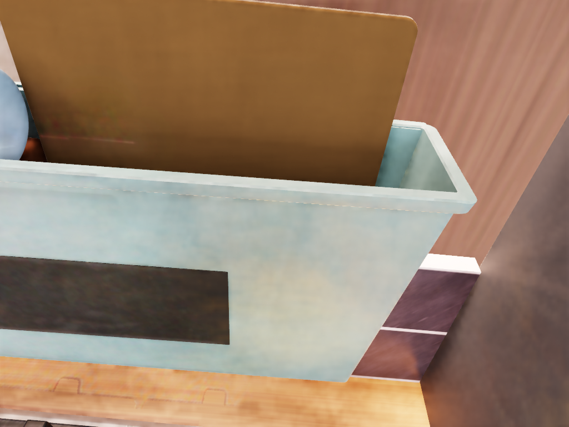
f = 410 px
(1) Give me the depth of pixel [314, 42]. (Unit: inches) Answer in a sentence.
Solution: Looking through the camera, pixel [314, 42] is about 4.6 inches away.
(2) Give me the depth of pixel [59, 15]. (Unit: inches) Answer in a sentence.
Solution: Looking through the camera, pixel [59, 15] is about 4.5 inches away.
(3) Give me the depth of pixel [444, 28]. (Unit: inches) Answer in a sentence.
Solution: Looking through the camera, pixel [444, 28] is about 9.9 inches away.
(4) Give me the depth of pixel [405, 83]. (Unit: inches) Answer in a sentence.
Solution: Looking through the camera, pixel [405, 83] is about 10.8 inches away.
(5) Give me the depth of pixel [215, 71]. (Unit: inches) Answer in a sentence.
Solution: Looking through the camera, pixel [215, 71] is about 4.8 inches away.
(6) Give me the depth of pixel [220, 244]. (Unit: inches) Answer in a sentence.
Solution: Looking through the camera, pixel [220, 244] is about 4.8 inches away.
